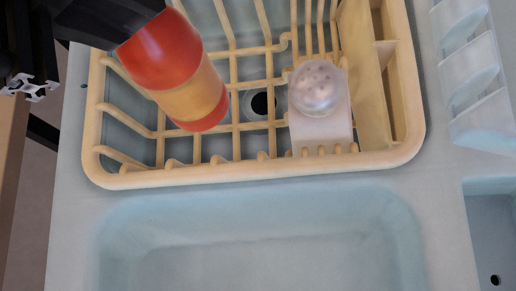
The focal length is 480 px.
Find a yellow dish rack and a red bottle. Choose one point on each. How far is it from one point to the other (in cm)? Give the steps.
Yellow dish rack: at (381, 132), depth ≈ 25.2 cm
Red bottle: at (158, 55), depth ≈ 17.9 cm
Gap in the image plane ≈ 10.5 cm
Depth gap = 25.2 - 17.9 = 7.3 cm
Total distance = sqrt(gap in the image plane^2 + depth gap^2) = sqrt(10.5^2 + 7.3^2) = 12.8 cm
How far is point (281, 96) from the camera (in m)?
0.329
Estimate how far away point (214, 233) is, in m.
0.295
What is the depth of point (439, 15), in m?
0.249
